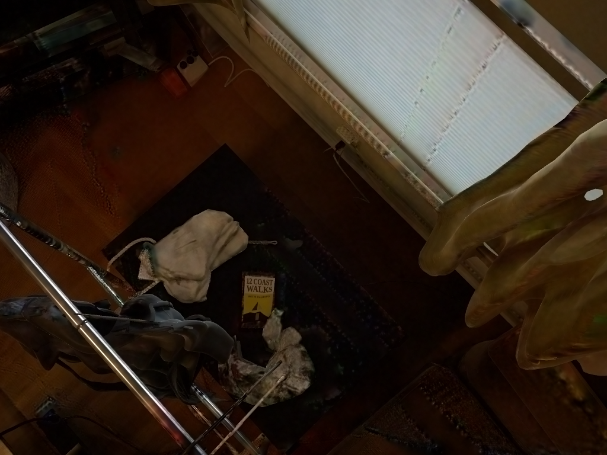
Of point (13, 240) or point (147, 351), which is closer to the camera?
point (13, 240)

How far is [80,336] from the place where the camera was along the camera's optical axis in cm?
121.4

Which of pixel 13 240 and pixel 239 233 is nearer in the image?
pixel 13 240

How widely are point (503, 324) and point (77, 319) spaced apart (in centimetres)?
204.9

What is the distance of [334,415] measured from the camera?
2.697 m

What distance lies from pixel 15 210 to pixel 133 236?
29.32 inches

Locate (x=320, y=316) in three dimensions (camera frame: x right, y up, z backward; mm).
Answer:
(58, -294, -2319)

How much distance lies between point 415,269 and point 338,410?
0.633 meters

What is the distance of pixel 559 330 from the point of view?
1.448 metres

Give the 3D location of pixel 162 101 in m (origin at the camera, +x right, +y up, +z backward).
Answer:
(-0.588, 0.526, -2.926)

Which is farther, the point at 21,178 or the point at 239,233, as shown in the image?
the point at 21,178

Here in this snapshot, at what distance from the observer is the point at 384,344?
2.308 meters

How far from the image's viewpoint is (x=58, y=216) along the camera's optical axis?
2814mm

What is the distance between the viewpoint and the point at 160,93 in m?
2.933

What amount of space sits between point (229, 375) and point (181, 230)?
19.49 inches

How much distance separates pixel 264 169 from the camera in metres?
2.882

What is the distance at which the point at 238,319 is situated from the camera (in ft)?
7.572
